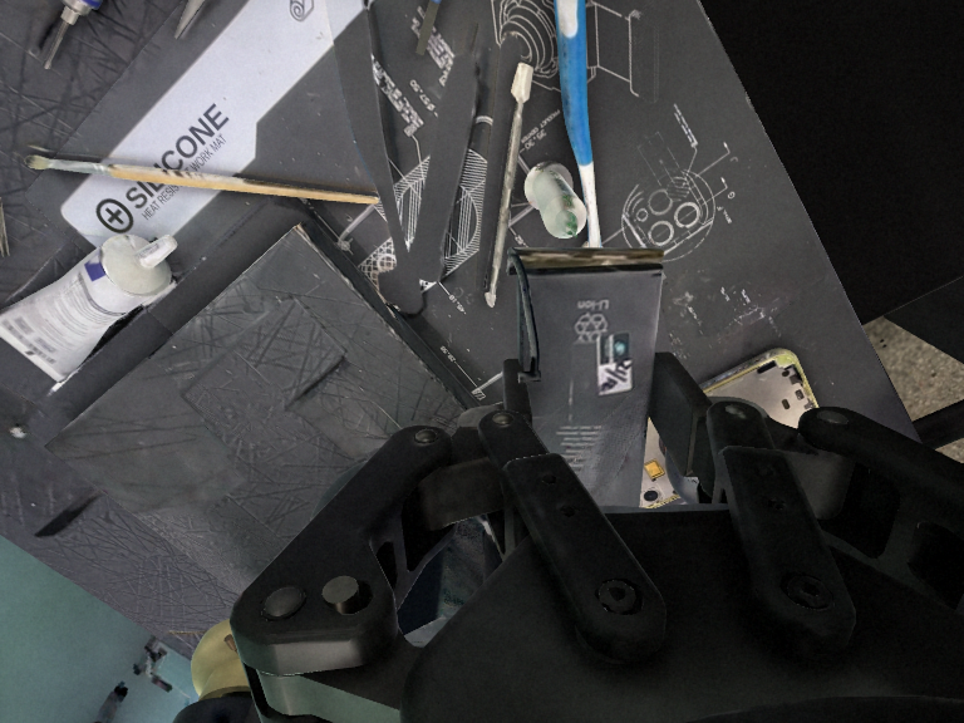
Input: Is the thin wooden stick at (141, 171) right of the gripper or left of it? Reply in plain English.
Output: From what I can see, left.
Input: How far does the TCP still need to travel forward to reach the level of the thin wooden stick at (141, 171)? Give it in metres. Reply in plain English.
Output: 0.151m along the approach axis.
Input: How far should the hand move laterally to line up with the white glue tube at (65, 332)? Give it in metres. Reply in plain English.
Output: Maybe 0.283m to the left.
Input: In the camera on the hand, the thin wooden stick at (141, 171) is how much up or down from the gripper center line? Give it in metres. Reply in plain English.
Output: Roughly 0.052m up.
Input: Advance the TCP 0.095m along its approach direction: would it remain short of the white glue tube at (65, 332)? Write 1 for yes and 0 for no.
Output: 1
